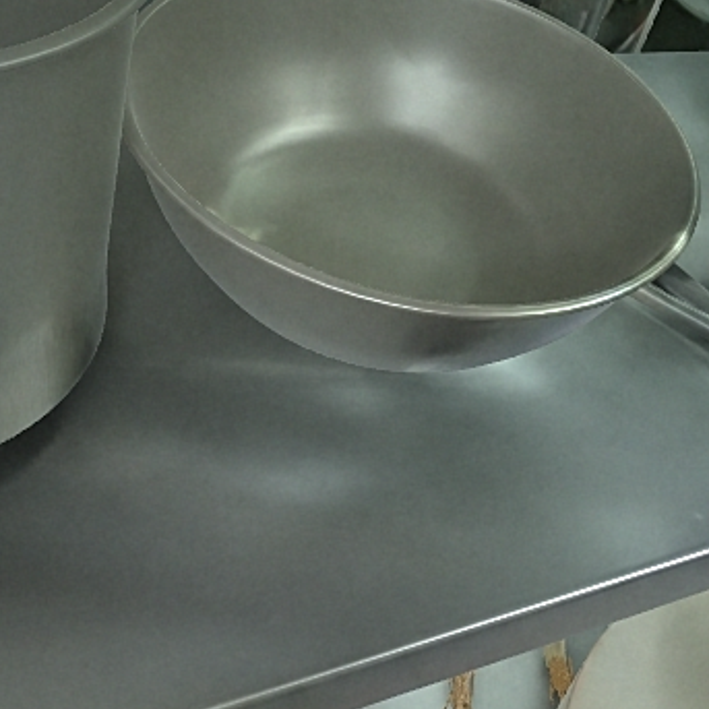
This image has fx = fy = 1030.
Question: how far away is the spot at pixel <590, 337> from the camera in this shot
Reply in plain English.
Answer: Along the camera's viewing axis, the spot at pixel <590, 337> is 410 mm out.

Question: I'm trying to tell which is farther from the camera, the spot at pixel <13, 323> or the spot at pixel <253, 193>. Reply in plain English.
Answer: Comparing the spot at pixel <253, 193> and the spot at pixel <13, 323>, the more distant object is the spot at pixel <253, 193>.

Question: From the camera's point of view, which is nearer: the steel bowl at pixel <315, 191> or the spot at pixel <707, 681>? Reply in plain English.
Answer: In this photo, of the steel bowl at pixel <315, 191> and the spot at pixel <707, 681>, the one closer to the camera is the steel bowl at pixel <315, 191>.

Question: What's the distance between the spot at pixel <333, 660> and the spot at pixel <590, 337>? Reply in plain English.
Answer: The spot at pixel <333, 660> and the spot at pixel <590, 337> are 174 mm apart.

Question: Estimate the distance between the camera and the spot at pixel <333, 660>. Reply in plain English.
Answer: Relative to the camera, the spot at pixel <333, 660> sits at a depth of 300 mm.

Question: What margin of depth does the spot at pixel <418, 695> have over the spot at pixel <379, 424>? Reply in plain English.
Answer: The additional distance from the camera to the spot at pixel <418, 695>, beyond the spot at pixel <379, 424>, is 447 mm.

